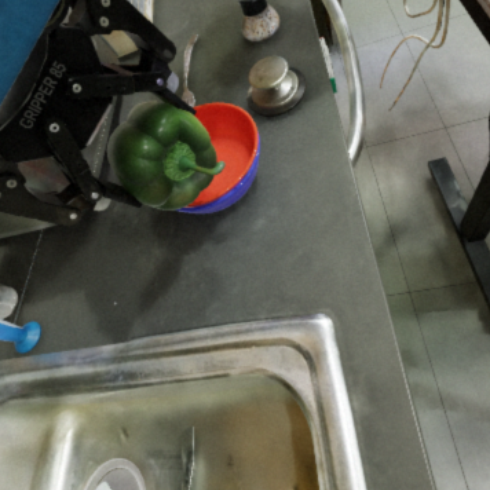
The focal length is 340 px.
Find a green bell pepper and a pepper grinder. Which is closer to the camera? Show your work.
Green bell pepper: pixel (149, 169), depth: about 23.9 cm
Pepper grinder: pixel (251, 3), depth: about 48.2 cm
Comparison: 23.9 < 48.2
Answer: green bell pepper
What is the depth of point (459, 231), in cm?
105.9
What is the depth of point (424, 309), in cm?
106.3
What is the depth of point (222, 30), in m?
0.57
